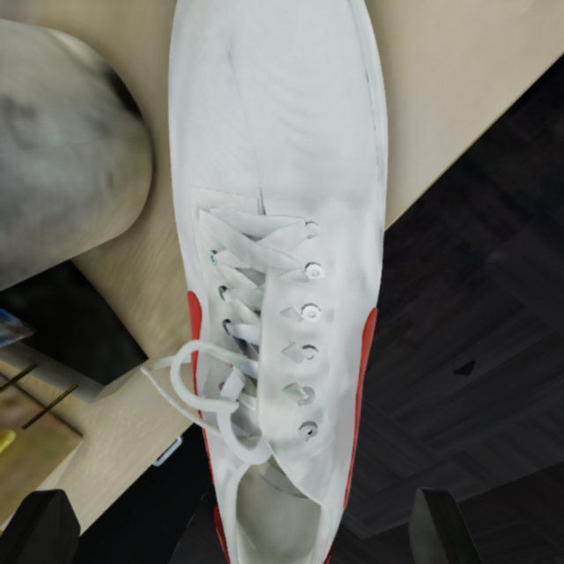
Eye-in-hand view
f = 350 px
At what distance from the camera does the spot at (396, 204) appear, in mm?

Around 134 mm.

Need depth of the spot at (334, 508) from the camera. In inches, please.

Around 5.1 in.

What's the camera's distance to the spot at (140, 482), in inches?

Around 52.1 in.

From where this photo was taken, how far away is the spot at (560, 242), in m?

Around 0.882 m.

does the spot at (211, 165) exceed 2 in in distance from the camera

Yes.

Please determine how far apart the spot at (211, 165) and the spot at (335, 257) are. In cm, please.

Around 4.9 cm.

